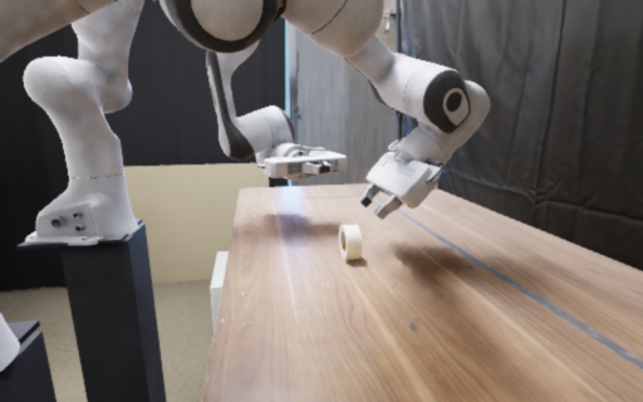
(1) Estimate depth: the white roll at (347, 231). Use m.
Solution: 0.682 m or so.
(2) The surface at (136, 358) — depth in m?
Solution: It's roughly 0.892 m from the lens.
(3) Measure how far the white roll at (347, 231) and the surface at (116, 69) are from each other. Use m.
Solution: Around 0.623 m, point to point.
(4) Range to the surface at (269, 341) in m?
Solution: 0.454 m or so.
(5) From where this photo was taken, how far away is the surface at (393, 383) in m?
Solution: The depth is 0.382 m.
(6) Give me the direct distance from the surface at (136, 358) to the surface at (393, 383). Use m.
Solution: I'd say 0.760 m.
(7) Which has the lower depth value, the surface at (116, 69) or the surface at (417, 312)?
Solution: I'd say the surface at (417, 312).
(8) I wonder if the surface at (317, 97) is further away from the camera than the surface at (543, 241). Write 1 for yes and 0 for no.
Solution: 1
